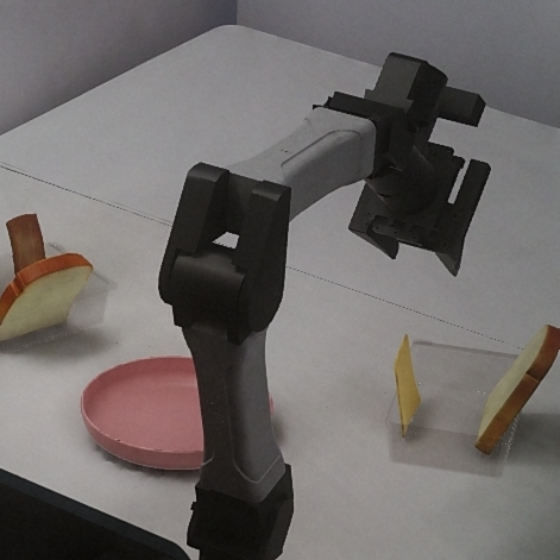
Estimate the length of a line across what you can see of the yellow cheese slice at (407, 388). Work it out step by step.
Real span: about 8.4 cm
Opposite edges: (402, 342), (411, 417)
Apparent span = sqrt((411 - 402)^2 + (417 - 342)^2) = 76 px
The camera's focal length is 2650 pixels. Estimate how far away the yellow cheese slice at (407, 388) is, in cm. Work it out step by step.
Depth = focal length * real span / apparent span = 2650 * 8.4 / 76 = 292.9 cm
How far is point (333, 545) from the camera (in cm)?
265.6
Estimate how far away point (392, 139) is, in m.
2.404
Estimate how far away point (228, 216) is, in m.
2.281
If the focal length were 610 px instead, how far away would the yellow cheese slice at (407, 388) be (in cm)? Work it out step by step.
Depth = focal length * real span / apparent span = 610 * 8.4 / 76 = 67.4 cm
